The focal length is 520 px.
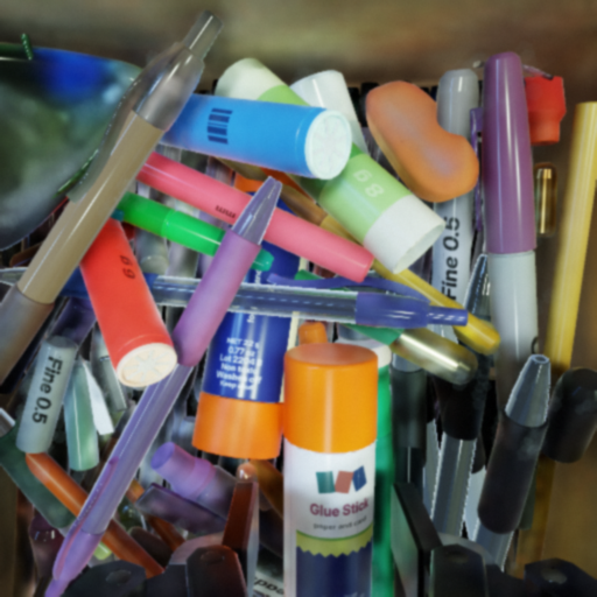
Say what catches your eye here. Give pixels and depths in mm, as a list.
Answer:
- brown pen (121, 156): 127 mm
- navy pen (310, 302): 141 mm
- green cylinder (401, 238): 133 mm
- red cylinder (111, 261): 145 mm

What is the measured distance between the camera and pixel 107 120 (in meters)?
0.139

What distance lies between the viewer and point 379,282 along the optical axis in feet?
0.471

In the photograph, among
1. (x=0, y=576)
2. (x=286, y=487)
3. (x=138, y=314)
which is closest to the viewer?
(x=138, y=314)

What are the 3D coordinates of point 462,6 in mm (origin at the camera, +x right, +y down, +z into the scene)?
(41, -72, 130)

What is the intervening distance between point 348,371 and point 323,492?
35 mm

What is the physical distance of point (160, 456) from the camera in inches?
6.42

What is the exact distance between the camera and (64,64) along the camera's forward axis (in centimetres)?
13.1

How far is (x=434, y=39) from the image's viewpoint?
0.151 m

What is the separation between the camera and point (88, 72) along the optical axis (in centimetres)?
13.3

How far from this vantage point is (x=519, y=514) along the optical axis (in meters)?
0.144

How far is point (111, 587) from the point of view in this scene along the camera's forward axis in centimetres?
10.8

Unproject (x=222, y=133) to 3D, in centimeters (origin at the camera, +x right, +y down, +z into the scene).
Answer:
(-1.9, -4.2, 13.2)

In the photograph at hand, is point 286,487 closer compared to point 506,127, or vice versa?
point 506,127

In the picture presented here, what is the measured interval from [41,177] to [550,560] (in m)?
0.157

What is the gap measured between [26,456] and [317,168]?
12.7 cm

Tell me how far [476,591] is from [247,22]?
0.465ft

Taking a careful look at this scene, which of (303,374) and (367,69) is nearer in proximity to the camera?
(303,374)
